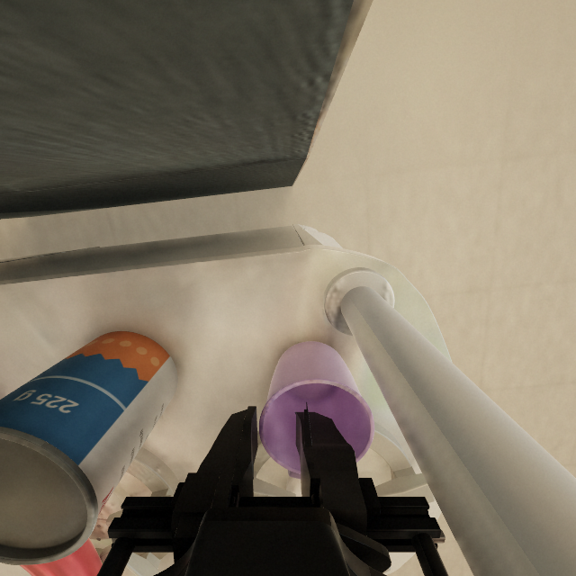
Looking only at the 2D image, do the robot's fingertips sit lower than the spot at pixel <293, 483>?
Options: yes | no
no
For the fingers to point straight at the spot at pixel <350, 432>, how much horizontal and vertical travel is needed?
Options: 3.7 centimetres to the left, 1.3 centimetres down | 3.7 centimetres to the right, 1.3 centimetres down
3.7 centimetres to the right, 1.3 centimetres down
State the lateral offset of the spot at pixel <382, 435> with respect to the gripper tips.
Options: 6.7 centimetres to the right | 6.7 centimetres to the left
6.7 centimetres to the right
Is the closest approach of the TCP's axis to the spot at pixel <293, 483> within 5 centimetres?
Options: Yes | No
No
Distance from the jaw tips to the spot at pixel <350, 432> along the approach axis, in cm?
0.7 centimetres
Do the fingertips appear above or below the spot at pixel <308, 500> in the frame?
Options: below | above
above
